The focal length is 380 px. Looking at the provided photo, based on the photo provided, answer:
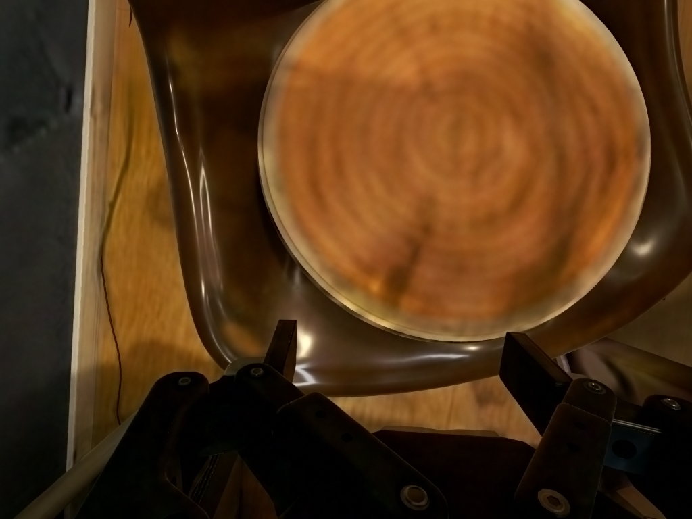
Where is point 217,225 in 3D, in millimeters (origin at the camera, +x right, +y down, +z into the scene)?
(-125, -33, 370)

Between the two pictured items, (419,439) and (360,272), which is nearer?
(419,439)

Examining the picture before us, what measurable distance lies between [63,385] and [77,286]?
8.50 inches

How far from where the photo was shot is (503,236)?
0.312 meters

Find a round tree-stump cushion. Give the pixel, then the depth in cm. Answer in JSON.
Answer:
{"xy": [374, 189], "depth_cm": 31.5}

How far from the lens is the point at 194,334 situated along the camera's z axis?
2.838 ft

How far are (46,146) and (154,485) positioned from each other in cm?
85.1

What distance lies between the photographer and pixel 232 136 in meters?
0.380

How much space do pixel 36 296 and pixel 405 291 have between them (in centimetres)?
74.0

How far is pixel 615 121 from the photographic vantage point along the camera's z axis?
1.039ft

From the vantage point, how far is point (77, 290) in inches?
31.01

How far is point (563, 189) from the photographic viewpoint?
1.026ft

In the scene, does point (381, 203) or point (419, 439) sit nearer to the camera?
point (419, 439)

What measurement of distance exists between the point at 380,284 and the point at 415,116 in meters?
0.143

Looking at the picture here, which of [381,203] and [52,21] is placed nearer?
[381,203]

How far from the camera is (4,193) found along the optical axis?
620 mm

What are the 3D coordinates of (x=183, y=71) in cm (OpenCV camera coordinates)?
(-14.8, -17.2, 34.6)

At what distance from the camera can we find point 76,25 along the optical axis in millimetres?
747
